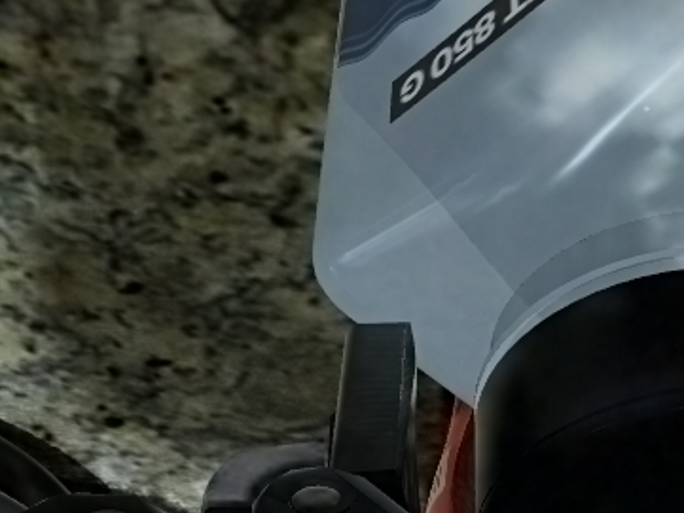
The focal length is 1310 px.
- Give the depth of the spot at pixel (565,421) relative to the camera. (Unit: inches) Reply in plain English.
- Looks like 5.2 inches.
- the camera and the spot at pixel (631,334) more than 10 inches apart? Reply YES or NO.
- NO
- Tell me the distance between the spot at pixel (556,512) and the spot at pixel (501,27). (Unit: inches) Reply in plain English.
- approx 2.5 inches
